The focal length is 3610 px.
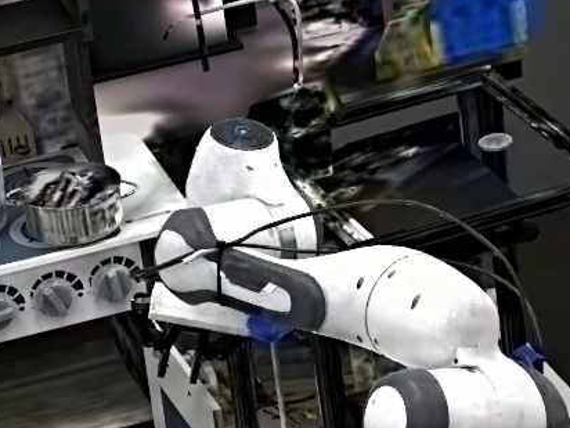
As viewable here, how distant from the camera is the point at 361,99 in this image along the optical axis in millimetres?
4607

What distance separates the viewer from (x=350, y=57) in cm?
470.3

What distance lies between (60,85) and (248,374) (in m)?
0.471

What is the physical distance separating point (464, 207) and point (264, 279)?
2.546 ft

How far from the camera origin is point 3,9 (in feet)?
14.178

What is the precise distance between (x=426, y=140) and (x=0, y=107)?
0.548 metres

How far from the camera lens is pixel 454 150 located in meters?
4.520

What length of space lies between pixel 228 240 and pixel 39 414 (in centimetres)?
74.0

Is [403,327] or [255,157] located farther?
[255,157]

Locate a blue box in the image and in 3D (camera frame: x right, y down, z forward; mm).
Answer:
[476,11], at (246, -259, 4637)

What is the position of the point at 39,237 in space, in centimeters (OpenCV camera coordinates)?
(-28.5, 2.7, 419.2)

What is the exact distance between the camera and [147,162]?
4372 mm

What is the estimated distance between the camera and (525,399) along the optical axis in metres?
3.508

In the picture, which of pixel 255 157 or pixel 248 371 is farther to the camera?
pixel 248 371

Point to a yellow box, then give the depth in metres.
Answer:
[396, 51], 4.617 metres

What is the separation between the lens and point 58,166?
4255 mm

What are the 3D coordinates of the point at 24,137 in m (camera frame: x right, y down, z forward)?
(-0.318, -0.093, 4.400)

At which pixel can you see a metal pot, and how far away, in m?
(69, 193), 4.179 m

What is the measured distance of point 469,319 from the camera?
351.4 cm
